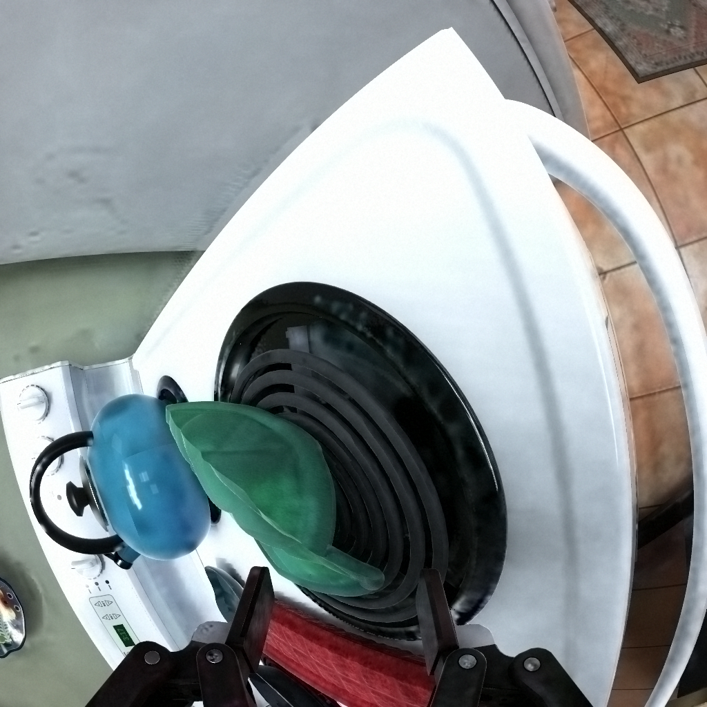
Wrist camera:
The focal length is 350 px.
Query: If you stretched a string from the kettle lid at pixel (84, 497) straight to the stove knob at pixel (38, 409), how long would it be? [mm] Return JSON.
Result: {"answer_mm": 175}
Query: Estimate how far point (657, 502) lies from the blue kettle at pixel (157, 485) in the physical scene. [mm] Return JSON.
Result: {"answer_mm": 1208}
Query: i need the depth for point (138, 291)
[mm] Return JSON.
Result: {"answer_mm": 637}
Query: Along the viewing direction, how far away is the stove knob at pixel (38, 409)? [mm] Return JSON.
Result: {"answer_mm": 332}
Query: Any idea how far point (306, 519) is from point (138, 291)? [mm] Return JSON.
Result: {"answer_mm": 714}
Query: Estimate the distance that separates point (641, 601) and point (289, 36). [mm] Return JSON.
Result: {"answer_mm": 1656}
